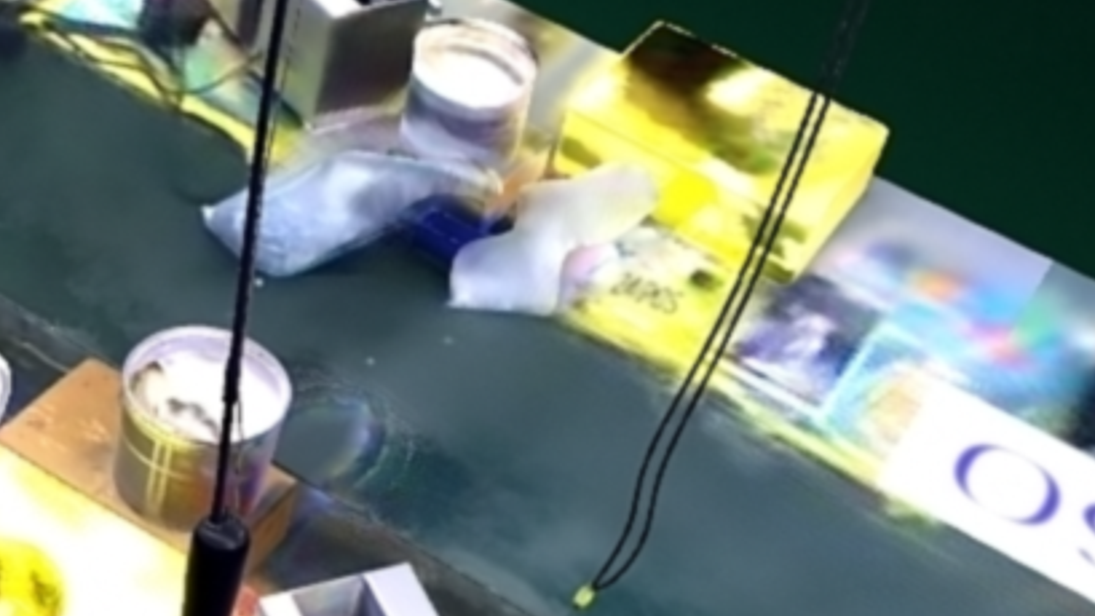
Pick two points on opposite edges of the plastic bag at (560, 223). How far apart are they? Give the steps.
Actual size ≈ 19.9 cm
Edges: (478, 307), (624, 160)
Size in the image = √((624 - 478)² + (307 - 160)²) = 207 px
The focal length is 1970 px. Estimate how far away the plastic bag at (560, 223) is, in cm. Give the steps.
Distance = focal length · actual size / size in the image = 1970 · 19.9 / 207 = 189.4 cm
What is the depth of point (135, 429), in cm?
147.9
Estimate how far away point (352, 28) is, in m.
1.973
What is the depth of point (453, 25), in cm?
195.1
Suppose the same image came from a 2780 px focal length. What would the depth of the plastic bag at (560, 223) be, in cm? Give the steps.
Distance = focal length · actual size / size in the image = 2780 · 19.9 / 207 = 267.3 cm
